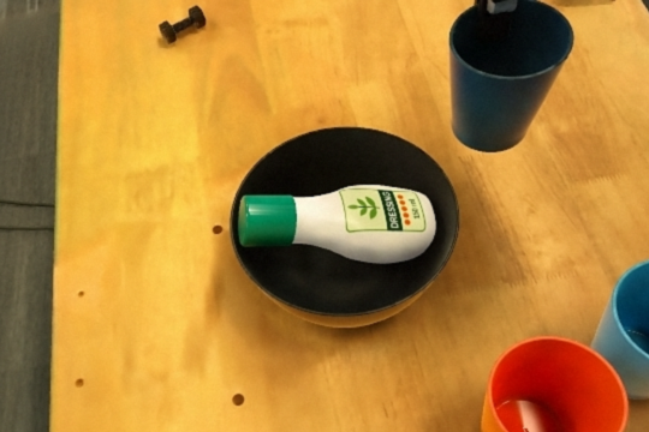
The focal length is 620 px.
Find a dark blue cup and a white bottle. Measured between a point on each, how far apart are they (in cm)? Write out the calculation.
Dark blue cup: pixel (494, 118), depth: about 43.0 cm
White bottle: pixel (392, 233), depth: about 46.0 cm
Difference across the image: about 10.0 cm
Depth difference = 46.0 - 43.0 = 3.0 cm
Total distance = sqrt(difference across the image^2 + depth difference^2) = sqrt(10.0^2 + 3.0^2) = 10.4 cm
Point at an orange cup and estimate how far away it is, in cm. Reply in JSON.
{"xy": [559, 390], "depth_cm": 42.1}
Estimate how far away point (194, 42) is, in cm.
67.6
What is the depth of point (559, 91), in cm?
57.5
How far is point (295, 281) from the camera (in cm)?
51.5
